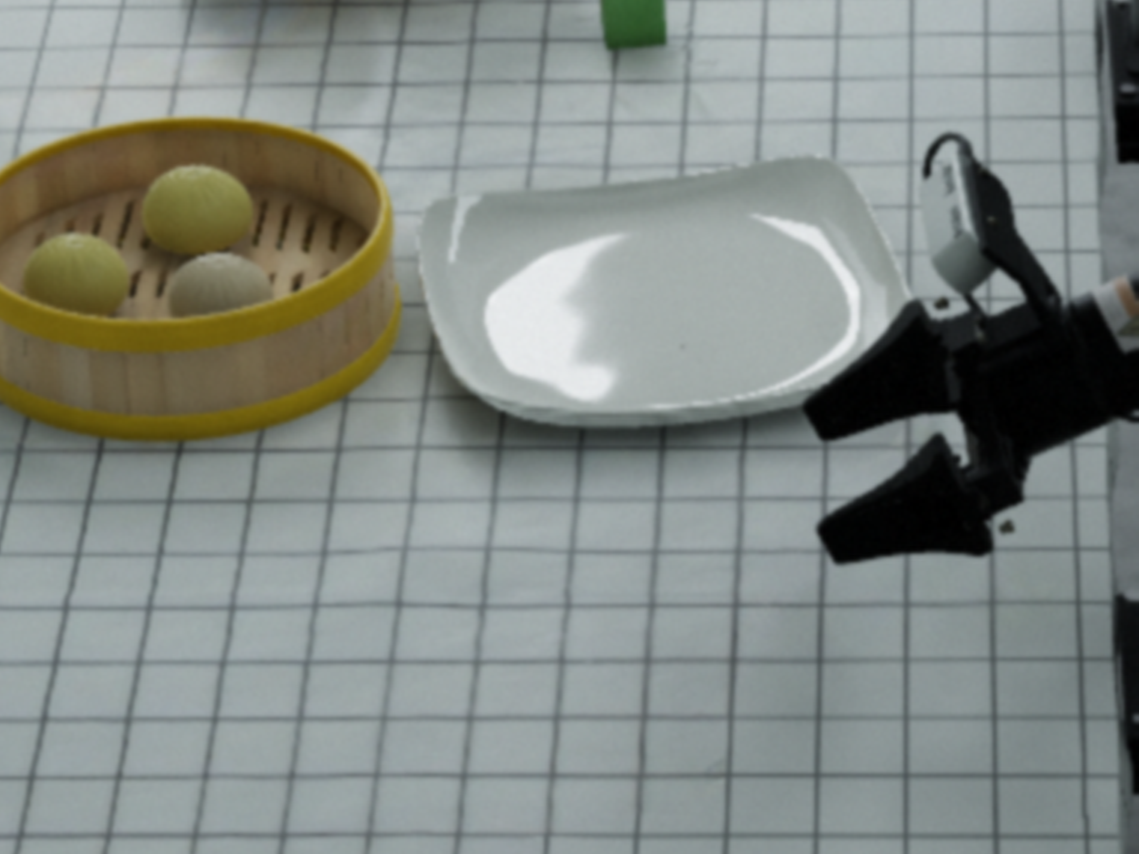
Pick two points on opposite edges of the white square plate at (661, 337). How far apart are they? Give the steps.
Actual size ≈ 23.7 cm
Opposite edges: (431, 324), (900, 271)
Size in pixels = √((900 − 431)² + (324 − 271)²) = 472 px
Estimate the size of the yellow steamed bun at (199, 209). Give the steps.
Actual size ≈ 5.5 cm
Opposite edges: (143, 209), (252, 209)
Size in pixels = 252 − 143 = 109 px
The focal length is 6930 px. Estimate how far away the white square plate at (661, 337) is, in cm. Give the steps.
Depth = focal length × actual size ÷ size in pixels = 6930 × 23.7 ÷ 472 = 348.0 cm
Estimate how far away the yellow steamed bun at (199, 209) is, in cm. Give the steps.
Depth = focal length × actual size ÷ size in pixels = 6930 × 5.5 ÷ 109 = 349.7 cm
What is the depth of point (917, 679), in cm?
317.4
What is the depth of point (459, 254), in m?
3.530
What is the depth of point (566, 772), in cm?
312.7
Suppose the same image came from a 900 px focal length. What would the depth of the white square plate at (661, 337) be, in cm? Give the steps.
Depth = focal length × actual size ÷ size in pixels = 900 × 23.7 ÷ 472 = 45.2 cm
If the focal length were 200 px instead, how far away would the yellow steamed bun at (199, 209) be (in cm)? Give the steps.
Depth = focal length × actual size ÷ size in pixels = 200 × 5.5 ÷ 109 = 10.1 cm
